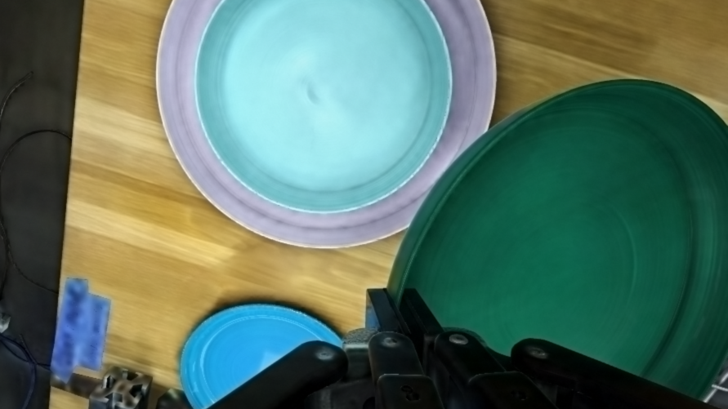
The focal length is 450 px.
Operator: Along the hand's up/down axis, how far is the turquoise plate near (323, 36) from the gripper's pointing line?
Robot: 5.0 in up
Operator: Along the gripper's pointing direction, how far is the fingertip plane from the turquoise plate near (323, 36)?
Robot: 7.3 in
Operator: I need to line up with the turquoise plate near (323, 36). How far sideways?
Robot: 0.6 in to the left
